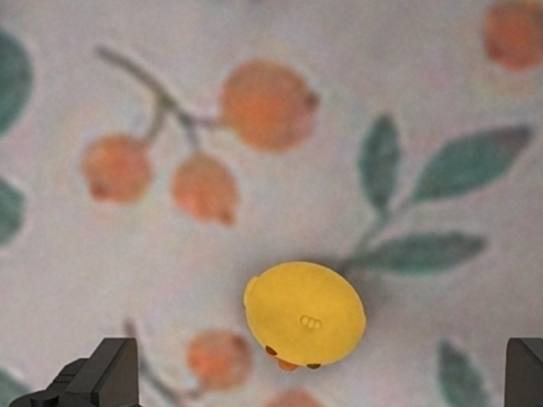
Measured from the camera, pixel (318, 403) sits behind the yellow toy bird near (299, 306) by 1.6 inches.
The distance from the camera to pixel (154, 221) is 10.1 inches.
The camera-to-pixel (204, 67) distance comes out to 9.8 inches.
